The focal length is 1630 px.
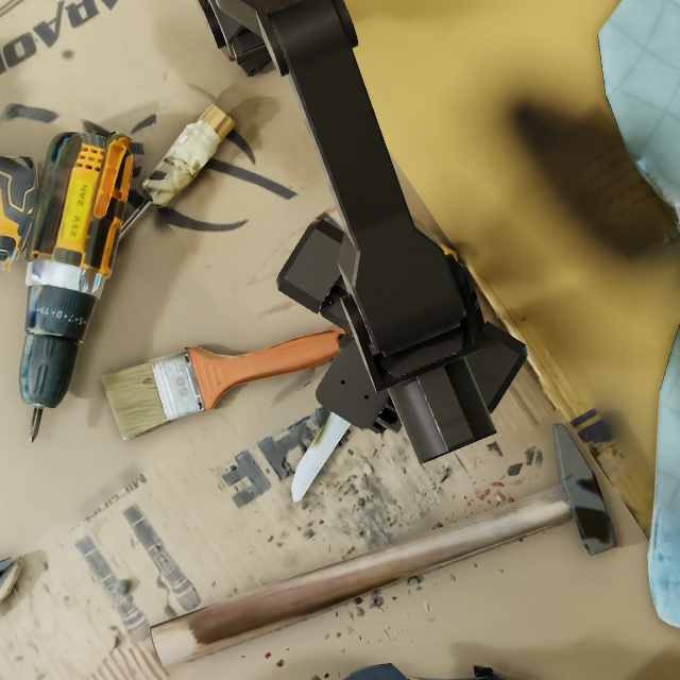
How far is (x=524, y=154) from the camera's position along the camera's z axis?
52.72 inches

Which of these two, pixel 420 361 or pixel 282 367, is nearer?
pixel 420 361

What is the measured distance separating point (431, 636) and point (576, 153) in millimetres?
410

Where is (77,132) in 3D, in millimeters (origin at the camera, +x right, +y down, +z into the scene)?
(-208, -164, 1287)

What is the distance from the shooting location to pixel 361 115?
95.8 cm

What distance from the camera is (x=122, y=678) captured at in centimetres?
129.2

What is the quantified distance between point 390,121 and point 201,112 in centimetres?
15.6

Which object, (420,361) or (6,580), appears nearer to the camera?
(420,361)

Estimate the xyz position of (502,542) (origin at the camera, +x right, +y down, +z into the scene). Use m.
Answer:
(0.128, 0.159, 1.284)

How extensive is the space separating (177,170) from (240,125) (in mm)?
71

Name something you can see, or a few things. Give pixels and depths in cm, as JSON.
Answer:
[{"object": "yellow handled knife", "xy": [333, 430], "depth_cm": 130.6}, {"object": "orange handled paintbrush", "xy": [192, 387], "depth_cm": 130.3}, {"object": "screwdriver", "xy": [184, 171], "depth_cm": 131.1}, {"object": "wooden handled hammer", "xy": [397, 562], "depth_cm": 127.5}]

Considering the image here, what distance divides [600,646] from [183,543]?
0.342 metres

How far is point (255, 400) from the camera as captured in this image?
1.316 metres

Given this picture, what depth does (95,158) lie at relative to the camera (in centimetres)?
127.5

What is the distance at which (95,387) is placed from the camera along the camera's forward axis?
1318mm

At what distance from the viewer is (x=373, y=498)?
130.7 centimetres

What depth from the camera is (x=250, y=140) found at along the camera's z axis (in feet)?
4.398
